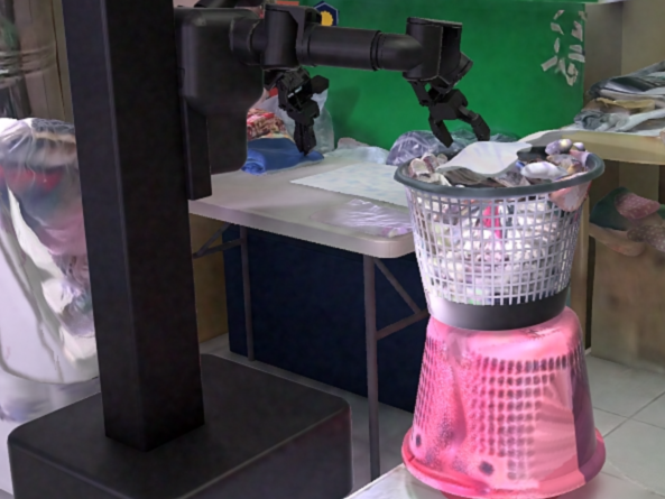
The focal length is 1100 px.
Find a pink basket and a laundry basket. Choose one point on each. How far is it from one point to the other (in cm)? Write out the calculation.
Pink basket: pixel (517, 428), depth: about 231.9 cm
Laundry basket: pixel (464, 319), depth: about 231.2 cm
Offset in the image plane: about 25.7 cm
Depth offset = 231.9 - 231.2 = 0.7 cm
Straight-line distance = sqrt(offset in the image plane^2 + depth offset^2) = sqrt(25.7^2 + 0.7^2) = 25.7 cm
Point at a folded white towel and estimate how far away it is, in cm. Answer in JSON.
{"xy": [373, 222], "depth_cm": 264.4}
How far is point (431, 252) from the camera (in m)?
2.307
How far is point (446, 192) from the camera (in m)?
2.180
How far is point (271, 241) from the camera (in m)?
3.495
